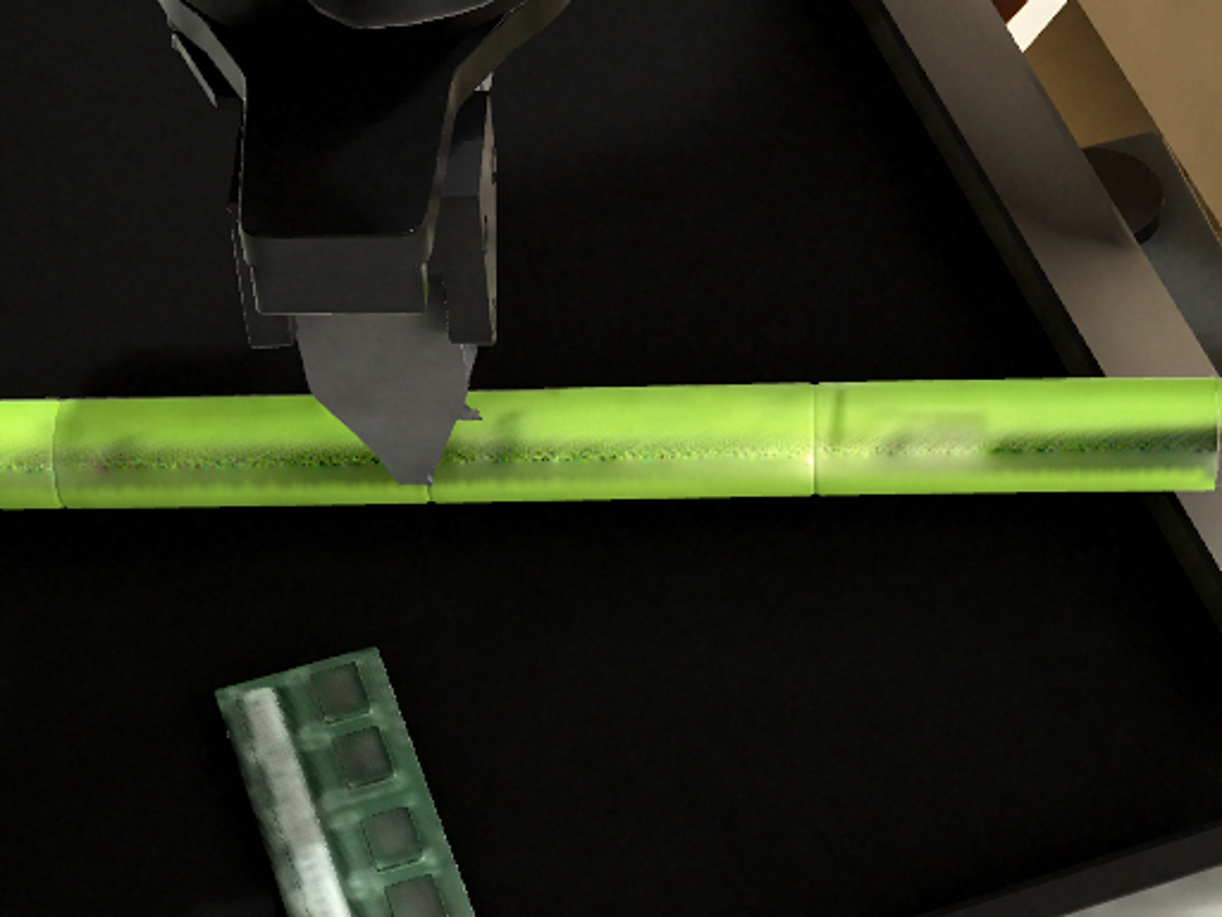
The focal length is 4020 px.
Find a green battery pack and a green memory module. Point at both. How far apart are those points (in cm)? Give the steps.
Green battery pack: at (161, 459), depth ≈ 68.5 cm
Green memory module: at (359, 803), depth ≈ 65.8 cm
Offset across the image ≈ 6.6 cm
Depth offset = 68.5 - 65.8 = 2.7 cm
Distance = √(offset across the image² + depth offset²) = √(6.6² + 2.7²) = 7.1 cm
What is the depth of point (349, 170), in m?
0.561
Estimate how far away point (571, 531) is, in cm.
70.0
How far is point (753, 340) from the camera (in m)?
0.729
